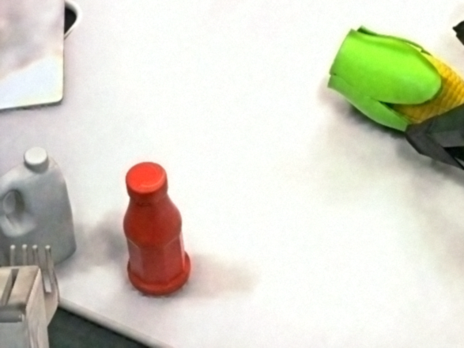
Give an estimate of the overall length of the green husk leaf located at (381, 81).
about 0.2 feet
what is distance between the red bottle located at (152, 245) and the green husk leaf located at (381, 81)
about 0.5 feet
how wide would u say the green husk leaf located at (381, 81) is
about 0.1 feet
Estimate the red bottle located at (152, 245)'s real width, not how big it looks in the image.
about 0.1 feet
